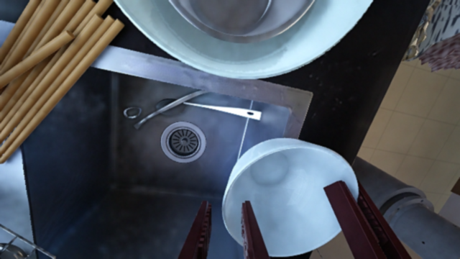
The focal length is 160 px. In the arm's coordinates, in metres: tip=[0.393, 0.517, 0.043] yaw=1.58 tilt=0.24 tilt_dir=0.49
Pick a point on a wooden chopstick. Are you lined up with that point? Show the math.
Wooden chopstick: at (90, 26)
Going straight down, the gripper lands at: (225, 208)
Offset right in the image ≈ -0.125 m
Offset up in the image ≈ 0.146 m
Image right, in the arm's axes = (cos(yaw), sin(yaw)) = (cos(1.58), sin(1.58)) = (-0.009, 1.000)
Image up, in the arm's axes = (-sin(yaw), cos(yaw)) = (-1.000, -0.009)
Move = offset right × image right + offset up × image up = -0.125 × (-0.009, 1.000) + 0.146 × (-1.000, -0.009) = (-0.145, -0.126) m
Goal = tip + move = (0.393, 0.517) + (-0.145, -0.126) = (0.248, 0.391) m
Distance to move = √((-0.145)² + (-0.126)²) = 0.192 m
Lined up (within 0.02 m)? 0.192 ≥ 0.02, so no
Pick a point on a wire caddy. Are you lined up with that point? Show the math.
Wire caddy: at (42, 250)
Going straight down, the gripper lands at: (225, 208)
Offset right in the image ≈ -0.215 m
Offset up in the image ≈ -0.099 m
Image right, in the arm's axes = (cos(yaw), sin(yaw)) = (cos(1.58), sin(1.58)) = (-0.009, 1.000)
Image up, in the arm's axes = (-sin(yaw), cos(yaw)) = (-1.000, -0.009)
Move = offset right × image right + offset up × image up = -0.215 × (-0.009, 1.000) + (-0.099) × (-1.000, -0.009) = (0.101, -0.214) m
Goal = tip + move = (0.393, 0.517) + (0.101, -0.214) = (0.494, 0.303) m
Distance to move = √(0.101² + (-0.214)²) = 0.237 m
Lined up (within 0.02 m)? 0.237 ≥ 0.02, so no
